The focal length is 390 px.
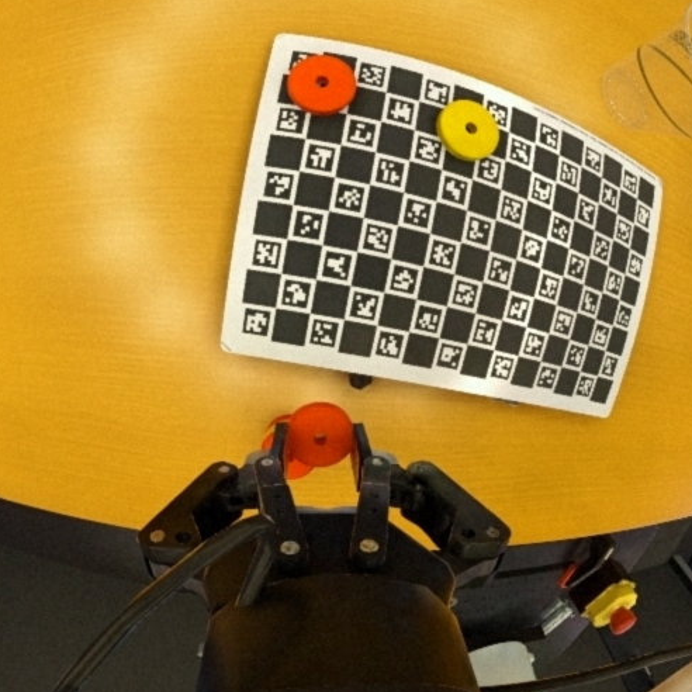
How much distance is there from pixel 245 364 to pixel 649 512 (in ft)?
1.622

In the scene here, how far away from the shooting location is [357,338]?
0.232m

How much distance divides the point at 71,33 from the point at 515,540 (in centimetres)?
57.1

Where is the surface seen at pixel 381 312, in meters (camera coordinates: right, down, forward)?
(0.021, -0.019, 0.230)

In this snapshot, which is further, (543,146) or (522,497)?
(522,497)

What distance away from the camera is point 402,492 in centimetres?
16.7

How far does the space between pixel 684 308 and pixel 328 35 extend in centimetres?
36.2

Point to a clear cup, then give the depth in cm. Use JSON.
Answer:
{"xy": [635, 89], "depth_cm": 17.0}

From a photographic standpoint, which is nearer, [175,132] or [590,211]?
[175,132]

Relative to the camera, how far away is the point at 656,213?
232 mm

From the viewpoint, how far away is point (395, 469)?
174 millimetres

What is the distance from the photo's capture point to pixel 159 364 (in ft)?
0.808

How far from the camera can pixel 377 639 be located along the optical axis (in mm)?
63

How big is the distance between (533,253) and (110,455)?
13.52 inches

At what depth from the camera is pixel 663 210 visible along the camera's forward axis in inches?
9.48

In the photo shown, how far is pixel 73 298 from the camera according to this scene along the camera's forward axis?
0.736 feet

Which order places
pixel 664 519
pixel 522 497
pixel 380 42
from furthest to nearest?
pixel 664 519 > pixel 522 497 > pixel 380 42

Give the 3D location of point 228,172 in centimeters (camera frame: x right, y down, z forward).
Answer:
(-6.8, -10.6, 21.3)

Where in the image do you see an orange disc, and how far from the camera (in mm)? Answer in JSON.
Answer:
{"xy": [303, 435], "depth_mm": 204}
